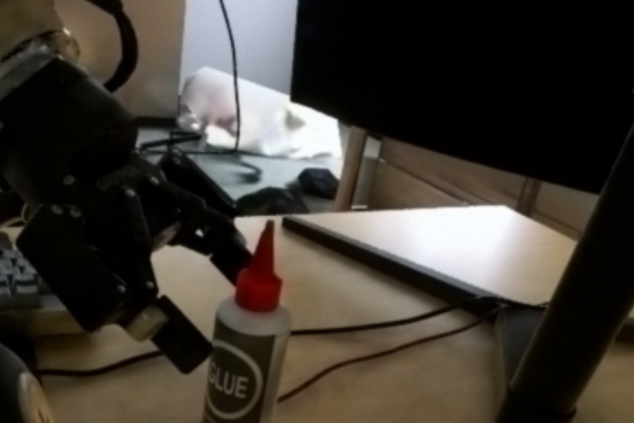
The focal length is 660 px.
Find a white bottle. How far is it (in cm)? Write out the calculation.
Location: (247, 342)
Opposite edges: (207, 378), (279, 389)
Span in pixels = sqrt((279 - 207)^2 + (389 - 378)^2) = 73 px
Physical span ≈ 4.1 cm
Distance = focal length * physical span / span in pixels = 660 * 4.1 / 73 = 37.1 cm
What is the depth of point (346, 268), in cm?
67.0
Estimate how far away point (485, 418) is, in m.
0.47
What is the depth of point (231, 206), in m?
0.41
